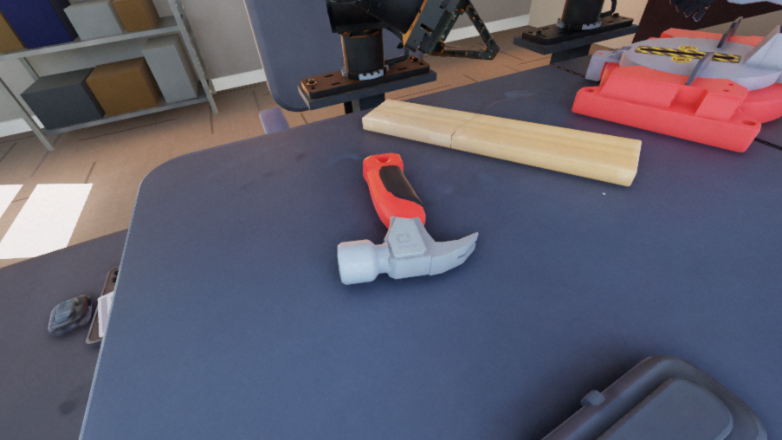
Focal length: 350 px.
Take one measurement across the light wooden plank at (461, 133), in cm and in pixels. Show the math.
True size: about 28.4 cm
Opposite edges: (362, 117), (638, 163)
Size in pixels = sqrt((638 - 362)^2 + (163 - 117)^2) = 280 px
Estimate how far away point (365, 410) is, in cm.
19.0
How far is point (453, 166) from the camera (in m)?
0.36
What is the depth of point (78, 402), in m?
0.48
